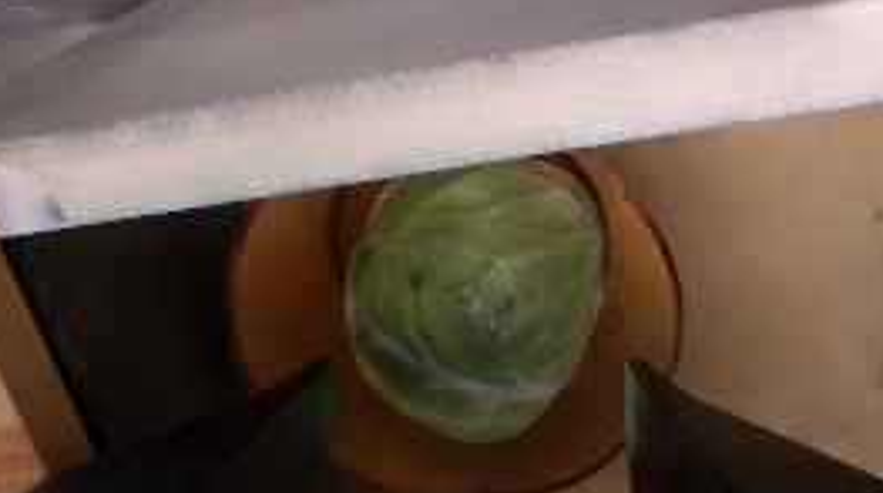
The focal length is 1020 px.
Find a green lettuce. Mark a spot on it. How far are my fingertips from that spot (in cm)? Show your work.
Where the fingertips would meet: at (479, 392), depth: about 18.5 cm
Green lettuce: at (522, 269), depth: about 17.9 cm
Forward = object depth - fingertip depth = 17.9 - 18.5 = -0.6 cm
Right of the fingertips: about 0.8 cm
Down from the fingertips: about -2.2 cm
Distance = sqrt(forward^2 + right^2 + down^2) = sqrt((-0.6)^2 + 0.8^2 + (-2.2)^2) = 2.4 cm
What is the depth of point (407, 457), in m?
0.21
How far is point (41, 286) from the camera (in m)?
0.14
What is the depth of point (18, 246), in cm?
14.2
